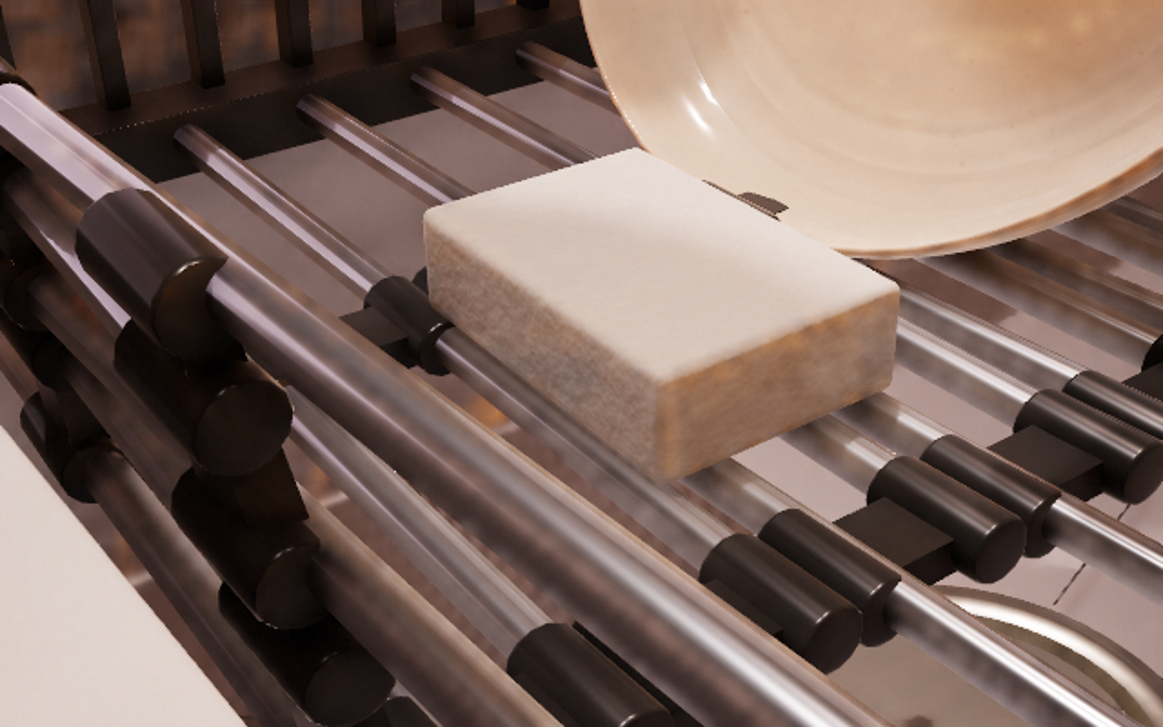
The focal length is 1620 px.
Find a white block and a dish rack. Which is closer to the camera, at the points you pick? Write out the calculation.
White block: at (696, 318), depth ≈ 23.2 cm
Dish rack: at (144, 348), depth ≈ 16.3 cm
Depths: 16.3 < 23.2
Closer: dish rack
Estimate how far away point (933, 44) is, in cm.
31.2
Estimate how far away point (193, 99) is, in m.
0.355
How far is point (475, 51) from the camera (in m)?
0.386
